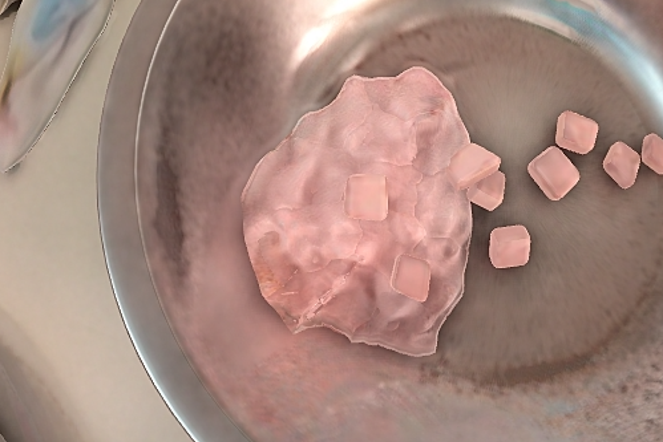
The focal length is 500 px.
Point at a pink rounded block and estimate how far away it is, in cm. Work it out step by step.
Location: (546, 165)
Endpoints: (538, 155), (568, 190)
Apparent size = √((568 − 538)² + (190 − 155)²) = 46 px
Real size ≈ 2.0 cm
Depth = focal length × real size / apparent size = 500 × 2.0 / 46 = 21.7 cm
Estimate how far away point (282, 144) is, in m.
0.207
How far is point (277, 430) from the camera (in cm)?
13.7
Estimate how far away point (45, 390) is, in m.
0.203
